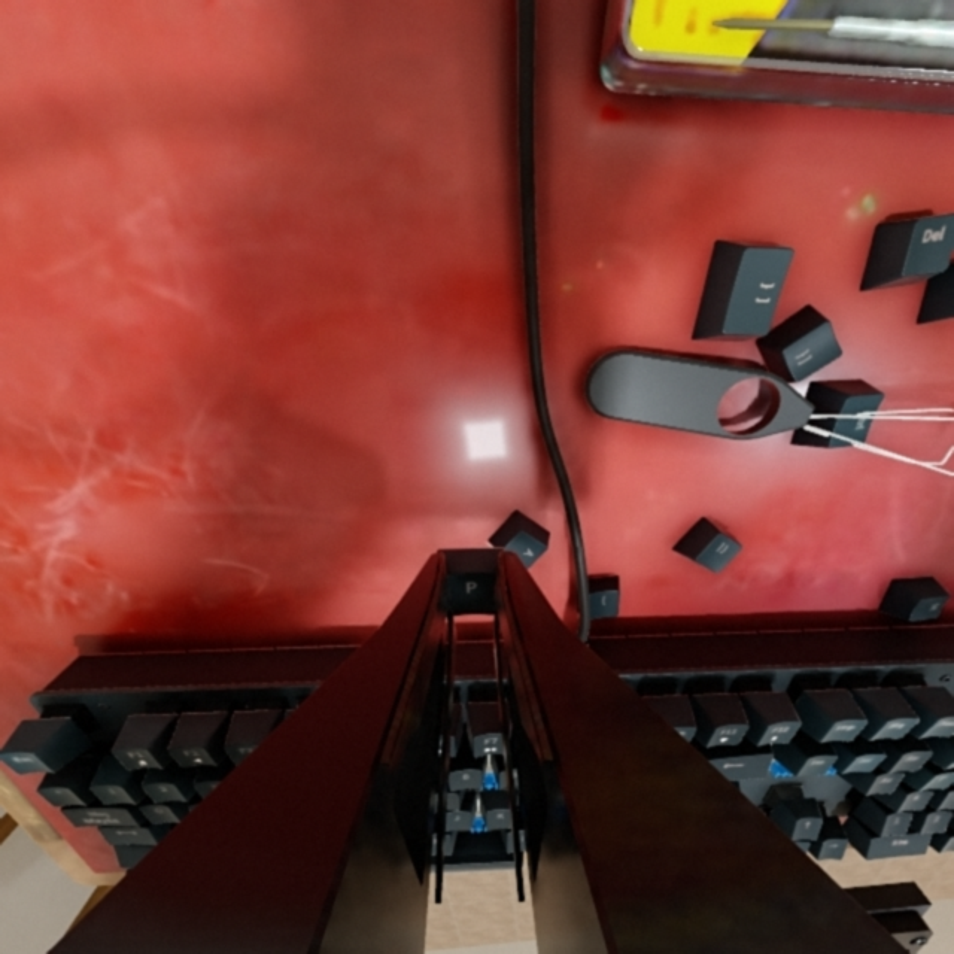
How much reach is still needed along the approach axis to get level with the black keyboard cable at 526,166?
0.054 m
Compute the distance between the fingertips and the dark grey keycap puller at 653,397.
0.081 m
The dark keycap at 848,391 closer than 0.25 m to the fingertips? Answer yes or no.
Yes
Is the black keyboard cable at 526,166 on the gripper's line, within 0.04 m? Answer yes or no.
No
